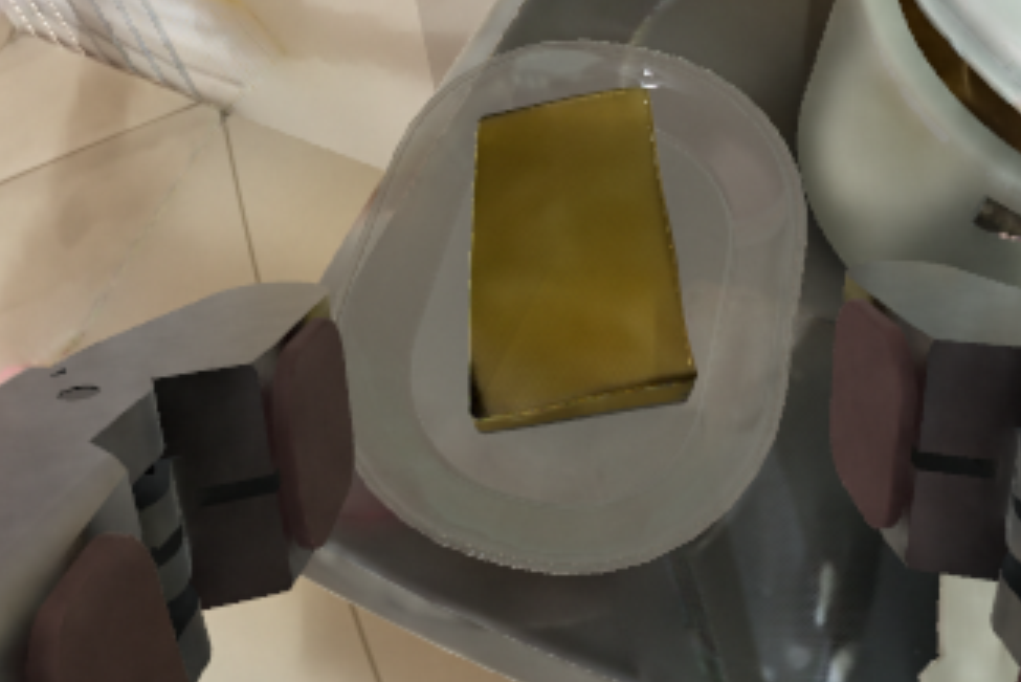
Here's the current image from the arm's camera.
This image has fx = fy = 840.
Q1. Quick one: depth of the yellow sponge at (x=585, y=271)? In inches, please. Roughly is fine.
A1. 11in

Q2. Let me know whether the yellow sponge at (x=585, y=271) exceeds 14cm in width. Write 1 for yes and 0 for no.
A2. 0

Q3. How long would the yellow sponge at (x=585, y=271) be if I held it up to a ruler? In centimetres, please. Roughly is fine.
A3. 12cm

